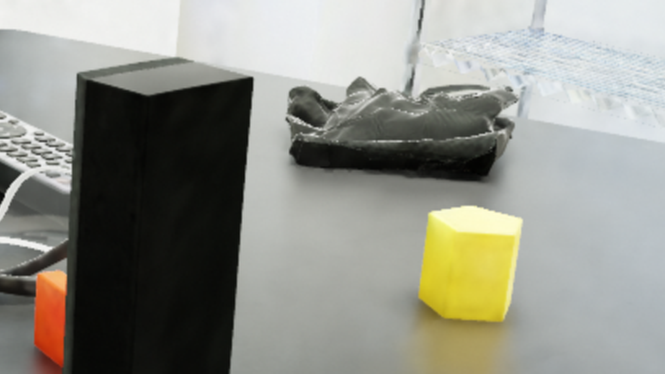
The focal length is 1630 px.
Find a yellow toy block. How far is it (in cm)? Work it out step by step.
Position in the image: (484, 252)
Opposite edges: (462, 319), (476, 207)
Apparent span = sqrt((476 - 462)^2 + (319 - 207)^2) = 113 px
True span ≈ 5.1 cm
Depth = focal length * true span / apparent span = 1630 * 5.1 / 113 = 73.6 cm
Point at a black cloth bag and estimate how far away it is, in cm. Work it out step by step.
Position in the image: (396, 138)
Opposite edges: (286, 120), (512, 130)
Apparent span = sqrt((512 - 286)^2 + (130 - 120)^2) = 226 px
True span ≈ 13.1 cm
Depth = focal length * true span / apparent span = 1630 * 13.1 / 226 = 94.5 cm
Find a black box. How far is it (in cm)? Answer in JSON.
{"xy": [191, 172], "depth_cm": 50.7}
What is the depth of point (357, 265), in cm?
74.8
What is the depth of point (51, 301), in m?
0.602
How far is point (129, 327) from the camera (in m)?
0.506
